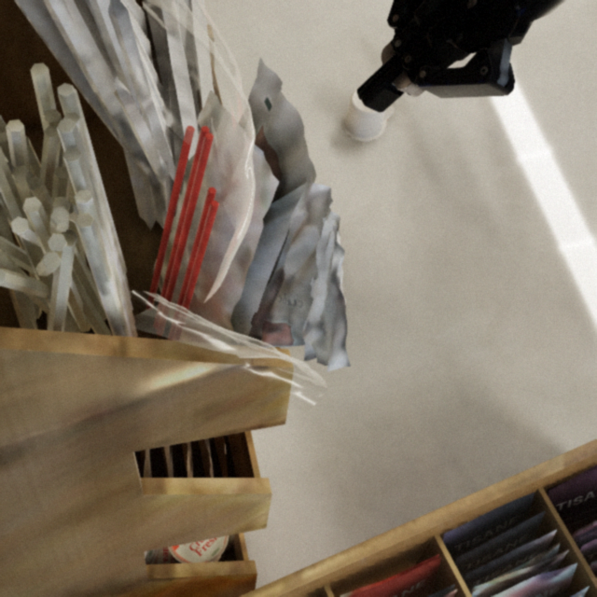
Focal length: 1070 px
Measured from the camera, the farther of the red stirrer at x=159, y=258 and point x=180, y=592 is point x=180, y=592.
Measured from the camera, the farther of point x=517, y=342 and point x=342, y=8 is point x=342, y=8.
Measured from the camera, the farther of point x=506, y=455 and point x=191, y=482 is point x=506, y=455.
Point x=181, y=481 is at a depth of 46 cm.
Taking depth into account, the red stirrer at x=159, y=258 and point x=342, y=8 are 56 cm apart.
